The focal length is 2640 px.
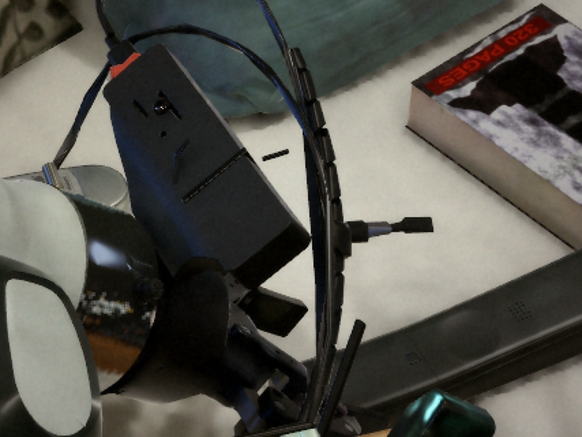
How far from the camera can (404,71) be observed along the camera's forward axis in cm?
150.2

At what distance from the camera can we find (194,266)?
1145 mm

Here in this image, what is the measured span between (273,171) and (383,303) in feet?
0.379

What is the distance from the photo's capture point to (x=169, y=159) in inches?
45.79

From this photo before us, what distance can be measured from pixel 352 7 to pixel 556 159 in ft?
0.486

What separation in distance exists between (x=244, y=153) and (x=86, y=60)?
37.6cm

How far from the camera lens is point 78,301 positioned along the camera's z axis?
3.654 feet

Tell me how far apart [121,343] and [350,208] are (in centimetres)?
30.6

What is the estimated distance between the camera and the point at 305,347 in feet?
4.432

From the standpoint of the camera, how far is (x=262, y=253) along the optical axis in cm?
112.0

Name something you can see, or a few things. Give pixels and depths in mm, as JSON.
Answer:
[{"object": "black handset", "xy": [380, 363], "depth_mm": 1312}]

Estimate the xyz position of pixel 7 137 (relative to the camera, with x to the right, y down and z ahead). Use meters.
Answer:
(-0.157, -0.045, 1.458)

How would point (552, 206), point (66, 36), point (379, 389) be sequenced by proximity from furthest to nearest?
point (66, 36), point (552, 206), point (379, 389)

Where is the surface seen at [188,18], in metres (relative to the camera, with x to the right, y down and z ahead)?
(-0.056, -0.109, 1.438)

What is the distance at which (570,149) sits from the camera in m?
1.409

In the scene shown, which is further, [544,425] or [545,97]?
[545,97]

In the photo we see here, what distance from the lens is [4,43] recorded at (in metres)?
1.479
